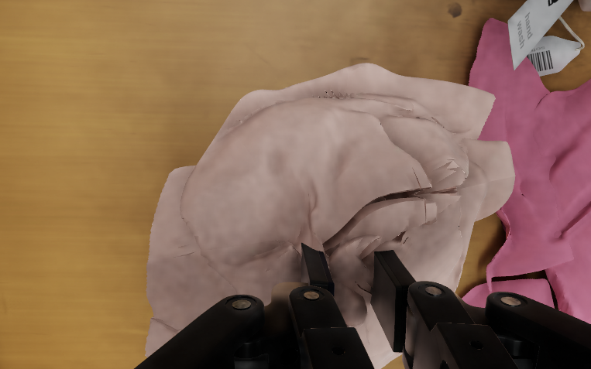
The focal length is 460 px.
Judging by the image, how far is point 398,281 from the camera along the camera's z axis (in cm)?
13.9

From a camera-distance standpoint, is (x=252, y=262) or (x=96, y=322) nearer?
(x=252, y=262)

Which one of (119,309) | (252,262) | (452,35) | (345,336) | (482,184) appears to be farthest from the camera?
(119,309)

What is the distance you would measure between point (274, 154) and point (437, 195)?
0.061 m

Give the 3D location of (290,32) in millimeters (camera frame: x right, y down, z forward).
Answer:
(-4, -95, 283)

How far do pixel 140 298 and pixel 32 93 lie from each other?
15.4 centimetres

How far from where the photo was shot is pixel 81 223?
304 mm

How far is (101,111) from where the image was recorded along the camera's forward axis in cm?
28.6

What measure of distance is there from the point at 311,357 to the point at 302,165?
86 mm

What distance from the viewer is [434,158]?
0.172 metres

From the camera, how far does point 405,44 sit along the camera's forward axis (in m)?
0.291

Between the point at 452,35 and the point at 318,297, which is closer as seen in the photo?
the point at 318,297

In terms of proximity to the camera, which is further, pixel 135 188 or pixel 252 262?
pixel 135 188

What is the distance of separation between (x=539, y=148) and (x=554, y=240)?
2.33 inches

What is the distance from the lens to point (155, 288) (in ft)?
0.596

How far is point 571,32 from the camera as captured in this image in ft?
0.934

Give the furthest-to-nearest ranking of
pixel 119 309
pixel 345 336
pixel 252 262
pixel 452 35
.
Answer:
pixel 119 309 → pixel 452 35 → pixel 252 262 → pixel 345 336

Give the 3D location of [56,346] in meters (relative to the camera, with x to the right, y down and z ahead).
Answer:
(-0.171, 0.116, 0.326)

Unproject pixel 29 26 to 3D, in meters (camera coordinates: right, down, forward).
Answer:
(-0.163, -0.096, 0.270)

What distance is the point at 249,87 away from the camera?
290 mm

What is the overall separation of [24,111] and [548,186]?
336 mm

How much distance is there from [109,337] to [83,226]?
8.5 centimetres

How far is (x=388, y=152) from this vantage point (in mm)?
168
